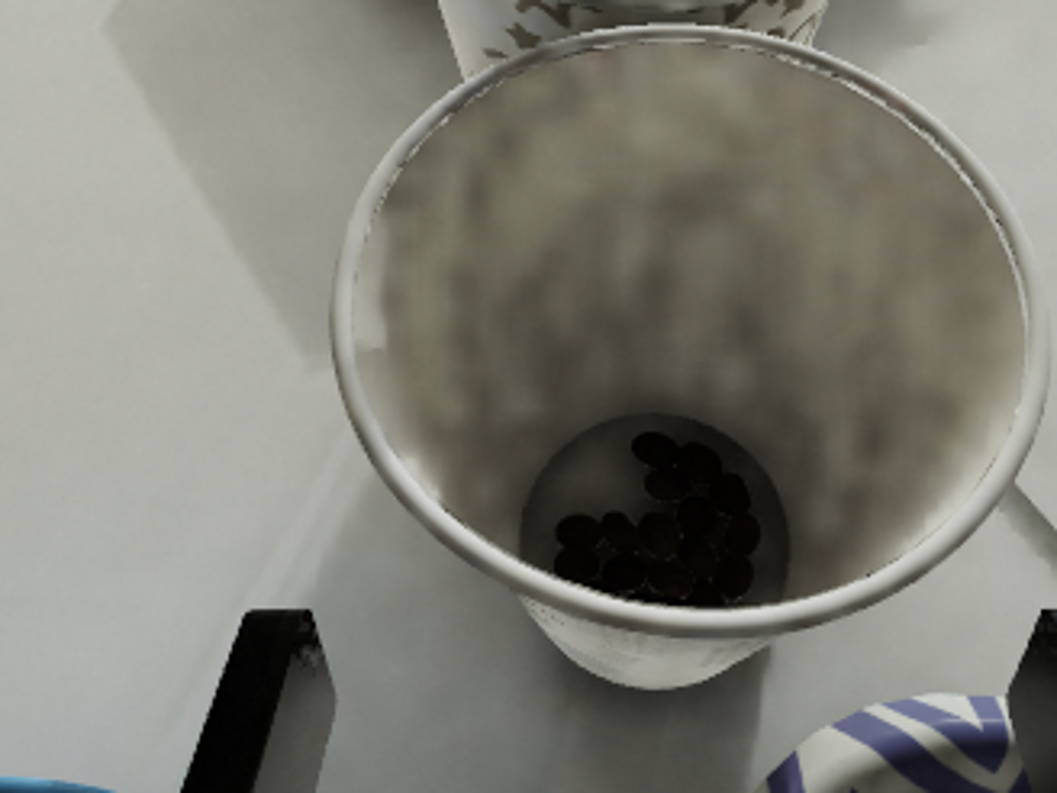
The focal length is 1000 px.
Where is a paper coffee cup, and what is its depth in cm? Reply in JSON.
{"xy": [549, 259], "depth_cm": 17.9}
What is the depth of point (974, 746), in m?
0.169
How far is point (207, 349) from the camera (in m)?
0.248
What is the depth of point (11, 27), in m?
0.306
